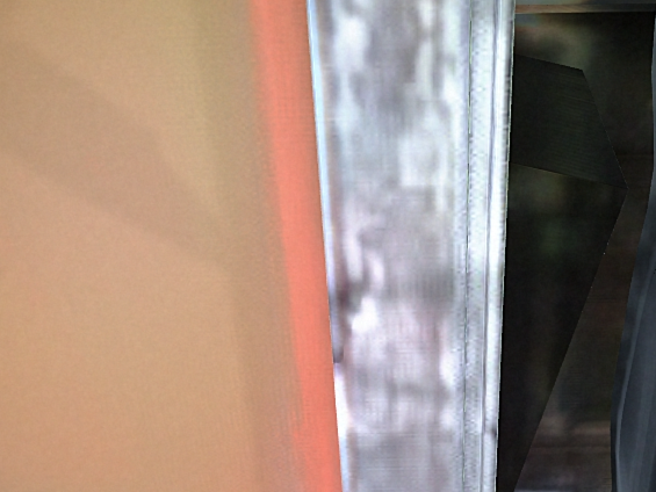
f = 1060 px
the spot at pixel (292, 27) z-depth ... 23.3 cm
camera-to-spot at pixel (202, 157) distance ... 25.2 cm
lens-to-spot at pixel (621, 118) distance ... 95.4 cm
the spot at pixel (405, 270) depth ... 23.9 cm
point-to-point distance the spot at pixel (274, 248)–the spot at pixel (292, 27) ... 5.8 cm
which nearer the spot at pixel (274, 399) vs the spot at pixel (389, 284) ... the spot at pixel (389, 284)
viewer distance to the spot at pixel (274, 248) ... 26.5 cm
